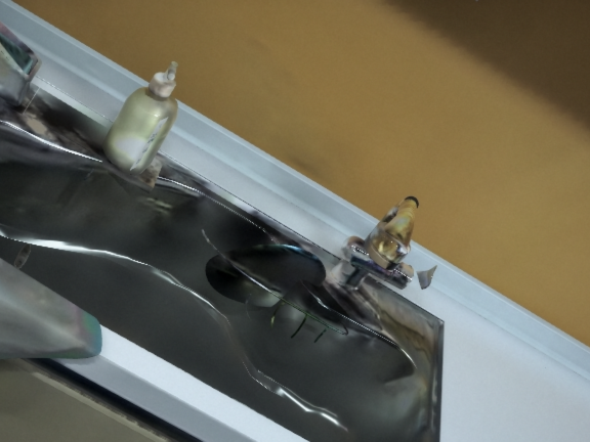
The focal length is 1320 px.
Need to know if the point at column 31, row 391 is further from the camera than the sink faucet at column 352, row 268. No
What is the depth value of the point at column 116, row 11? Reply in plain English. Maybe 7 ft.
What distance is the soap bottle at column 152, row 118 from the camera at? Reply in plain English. Close to 7 ft.
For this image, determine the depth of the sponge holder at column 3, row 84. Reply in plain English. 7 ft, roughly.
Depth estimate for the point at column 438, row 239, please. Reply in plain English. 7 ft or so.
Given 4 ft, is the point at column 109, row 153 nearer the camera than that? No
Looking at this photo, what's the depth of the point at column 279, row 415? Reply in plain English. 7 ft or so.
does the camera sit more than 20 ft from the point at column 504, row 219 No
